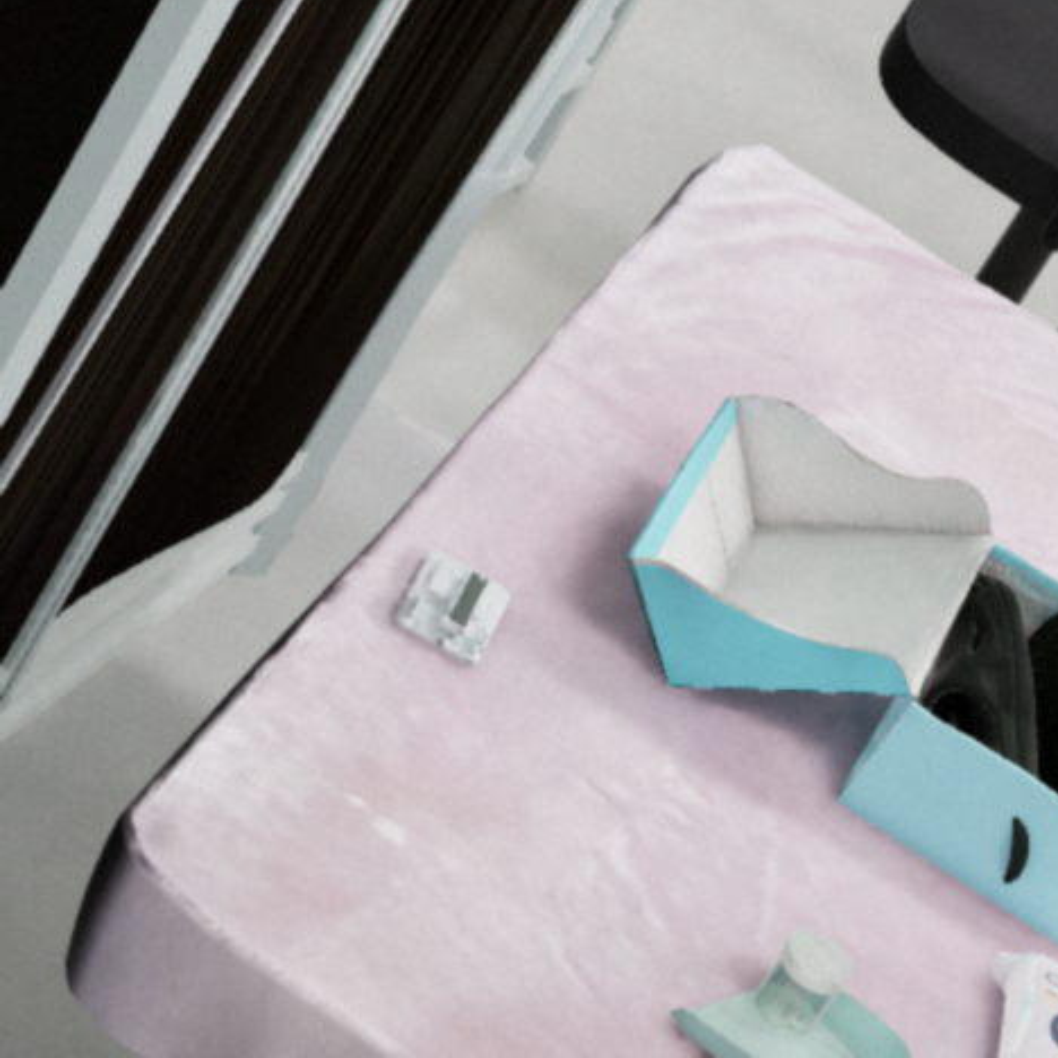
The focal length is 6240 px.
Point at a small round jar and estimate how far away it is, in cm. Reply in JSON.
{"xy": [794, 1011], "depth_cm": 413.5}
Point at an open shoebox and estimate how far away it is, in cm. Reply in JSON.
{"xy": [731, 573], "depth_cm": 457.9}
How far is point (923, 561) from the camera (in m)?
4.571
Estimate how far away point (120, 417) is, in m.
4.881
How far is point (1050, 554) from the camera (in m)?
4.853
